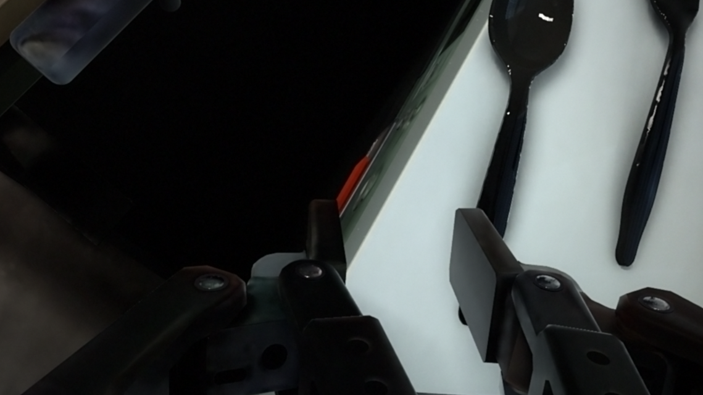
[request] What forward advance puts the fingertips level with the black plastic fork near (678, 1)? Roughly is fine. Reply in plain English.
[reply] The forward offset of the black plastic fork from the gripper's fingertips along the gripper's axis is 3 in.
[request] Quick one: gripper-relative move to pixel (496, 147), all three components? Roughly is fine. Reply in plain English.
[reply] Seen from the gripper's frame, the fingertips reach pixel (496, 147) by moving 2 in right, 0 in up and 2 in forward.
[request] Alignment to the black plastic fork, two components please: lateral and vertical. Roughly is fine. Reply in plain English.
[reply] To line the gripper up with the black plastic fork, it should move 5 in right and 2 in up.
[request] pixel (4, 59) relative to the jaws, all three axes please
Roughly is fine. Reply in plain English.
[reply] The displacement from the fingertips to pixel (4, 59) in the end-effector frame is 7 in left, 0 in up and 9 in forward.
